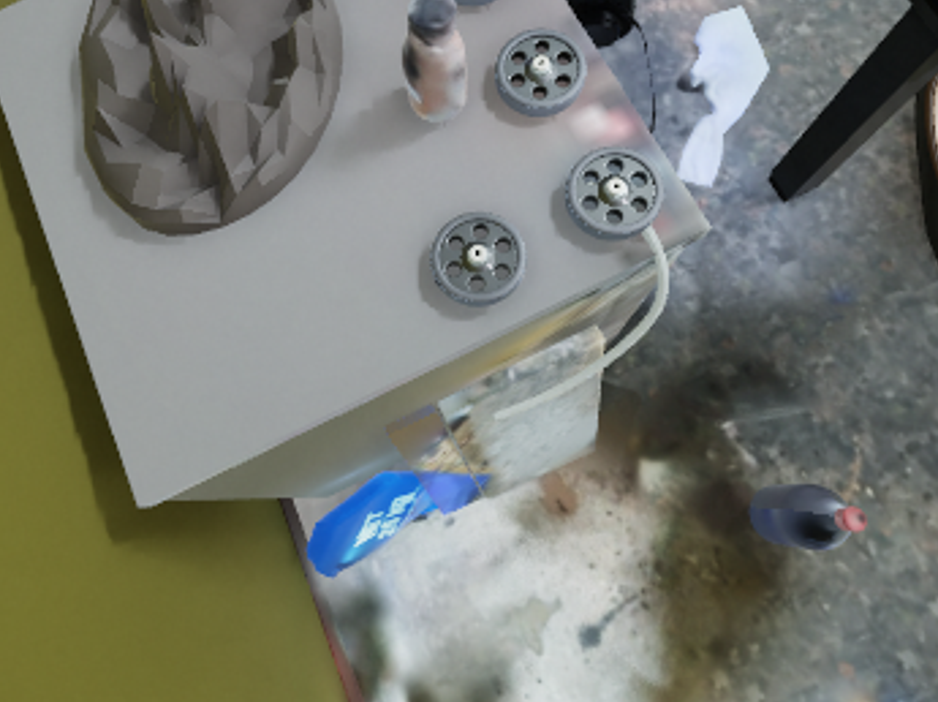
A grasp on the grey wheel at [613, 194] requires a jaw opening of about 2.1 inches.
